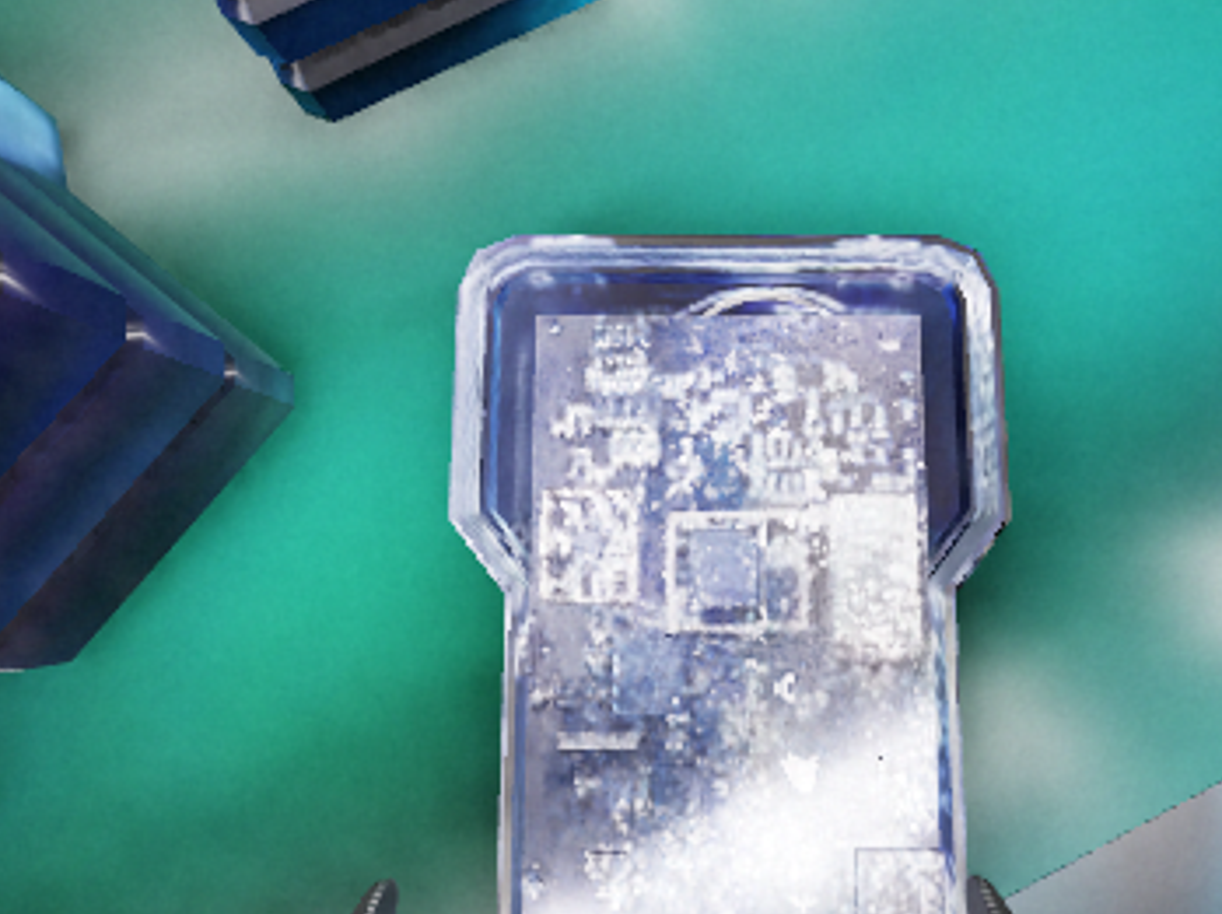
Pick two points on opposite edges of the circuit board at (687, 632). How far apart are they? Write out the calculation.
Real size ≈ 8.4 cm
Edge pixels: (505, 632), (955, 632)
Apparent size = 955 − 505 = 450 px
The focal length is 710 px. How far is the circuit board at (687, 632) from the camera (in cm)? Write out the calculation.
Depth = focal length × real size / apparent size = 710 × 8.4 / 450 = 13.3 cm
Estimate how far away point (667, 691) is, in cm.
13.2
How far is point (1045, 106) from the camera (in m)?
0.168
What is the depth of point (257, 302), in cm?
16.3
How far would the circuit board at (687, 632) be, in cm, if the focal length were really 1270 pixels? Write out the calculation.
Depth = focal length × real size / apparent size = 1270 × 8.4 / 450 = 23.7 cm
